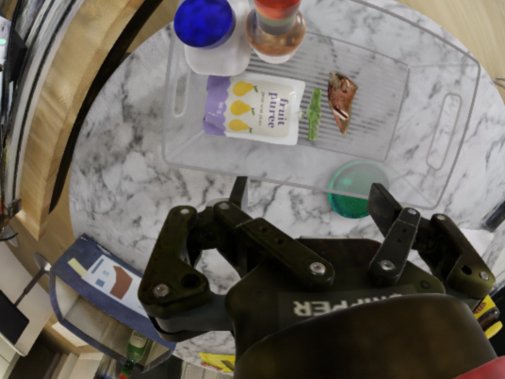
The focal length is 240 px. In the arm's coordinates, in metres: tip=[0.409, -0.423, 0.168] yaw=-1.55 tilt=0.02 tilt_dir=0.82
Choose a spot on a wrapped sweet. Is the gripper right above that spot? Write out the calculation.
Wrapped sweet: at (338, 82)
Spot straight below the gripper: (294, 142)
Error right in the picture: about 0.047 m
Error up in the picture: about 0.076 m
Picture right, in the arm's axes = (cos(yaw), sin(yaw)) = (cos(-1.55), sin(-1.55)) = (0.021, -1.000)
Picture up, in the arm's axes = (-sin(yaw), cos(yaw)) = (1.000, 0.021)
Move = error right * picture right + error up * picture up = 0.047 * (0.021, -1.000) + 0.076 * (1.000, 0.021) = (0.077, -0.045) m
New position = tip + move = (0.409, -0.423) + (0.077, -0.045) = (0.486, -0.468) m
Length of the move = sqrt(0.077^2 + (-0.045)^2) = 0.089 m
Lined up (within 0.02 m)? 0.089 >= 0.02, so no
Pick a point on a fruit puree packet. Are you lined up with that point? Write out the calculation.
Fruit puree packet: at (244, 107)
Spot straight below the gripper: (294, 142)
Error right in the picture: about -0.059 m
Error up in the picture: about 0.040 m
Picture right, in the arm's axes = (cos(yaw), sin(yaw)) = (cos(-1.55), sin(-1.55)) = (0.021, -1.000)
Picture up, in the arm's axes = (-sin(yaw), cos(yaw)) = (1.000, 0.021)
Move = error right * picture right + error up * picture up = -0.059 * (0.021, -1.000) + 0.040 * (1.000, 0.021) = (0.039, 0.060) m
New position = tip + move = (0.409, -0.423) + (0.039, 0.060) = (0.448, -0.363) m
Length of the move = sqrt(0.039^2 + 0.060^2) = 0.072 m
Lined up (within 0.02 m)? 0.072 >= 0.02, so no
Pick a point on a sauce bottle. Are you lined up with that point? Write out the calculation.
Sauce bottle: at (291, 34)
Spot straight below the gripper: (294, 142)
Error right in the picture: about -0.018 m
Error up in the picture: about 0.105 m
Picture right, in the arm's axes = (cos(yaw), sin(yaw)) = (cos(-1.55), sin(-1.55)) = (0.021, -1.000)
Picture up, in the arm's axes = (-sin(yaw), cos(yaw)) = (1.000, 0.021)
Move = error right * picture right + error up * picture up = -0.018 * (0.021, -1.000) + 0.105 * (1.000, 0.021) = (0.105, 0.020) m
New position = tip + move = (0.409, -0.423) + (0.105, 0.020) = (0.514, -0.403) m
Length of the move = sqrt(0.105^2 + 0.020^2) = 0.107 m
Lined up (within 0.02 m)? 0.107 >= 0.02, so no
